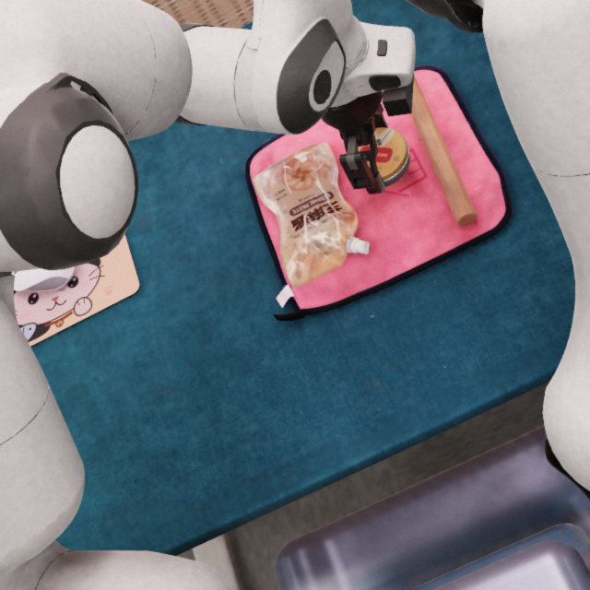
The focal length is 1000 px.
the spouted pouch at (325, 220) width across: 9 cm.
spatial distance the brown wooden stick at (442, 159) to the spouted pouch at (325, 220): 16 cm.
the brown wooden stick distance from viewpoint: 119 cm.
